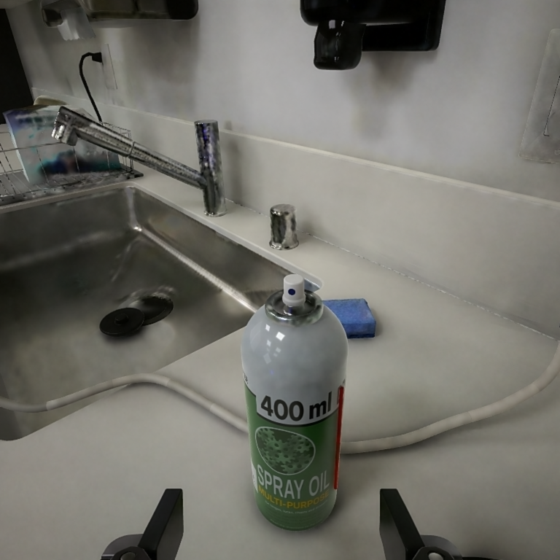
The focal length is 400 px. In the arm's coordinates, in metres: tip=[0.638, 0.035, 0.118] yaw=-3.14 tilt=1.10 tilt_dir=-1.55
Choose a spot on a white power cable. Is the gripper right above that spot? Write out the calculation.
White power cable: at (499, 407)
Spot straight below the gripper: below the image
Error right in the image ≈ 0.180 m
Error up in the image ≈ 0.123 m
Image right, in the arm's axes = (cos(yaw), sin(yaw)) = (cos(-3.14), sin(-3.14)) = (-1.000, -0.002)
Image up, in the arm's axes = (-sin(yaw), cos(yaw)) = (0.002, -1.000)
Move = error right · image right + error up · image up = 0.180 · (-1.000, -0.002) + 0.123 · (0.002, -1.000) = (-0.180, -0.123) m
Target = tip + move = (0.638, 0.035) + (-0.180, -0.123) = (0.458, -0.088) m
Length of the move = √((-0.180)² + (-0.123)²) = 0.218 m
Lined up (within 0.02 m)? 0.218 ≥ 0.02, so no
